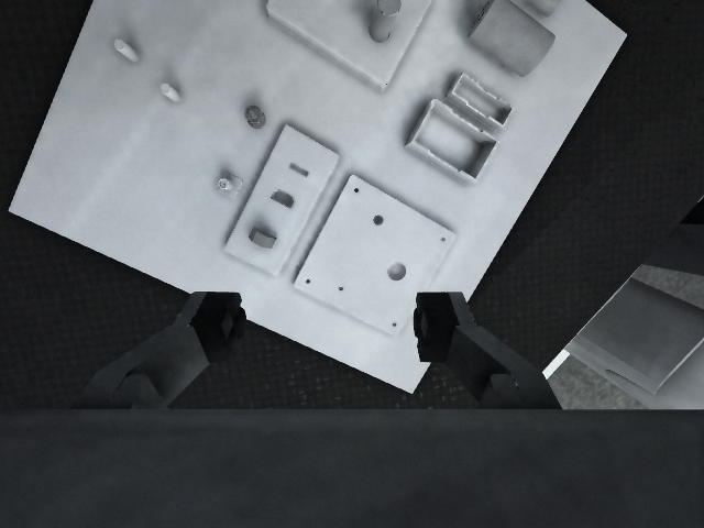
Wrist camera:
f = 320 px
Query: Which of the grey peg seen at [380, 18] and the thick grey cylinder sits nearer to my fingertips?
Result: the grey peg
Query: how far till the fingertips are even with the spot at pixel [95, 95]
Result: 7.6 inches
Query: quick check: the spot at pixel [95, 95] left or right of the tool tip
Result: left
Query: Need depth of the spot at pixel [316, 399] from the camera.
Result: 12.7 inches
Query: Say whether the arm needs to shift left or right to align with the spot at pixel [356, 222].
Result: right
Query: Estimate how much forward motion is left before the fingertips draw even with the spot at pixel [356, 222].
Result: 6.4 inches
Query: State whether the spot at pixel [316, 399] appears left or right of the gripper.
Result: left
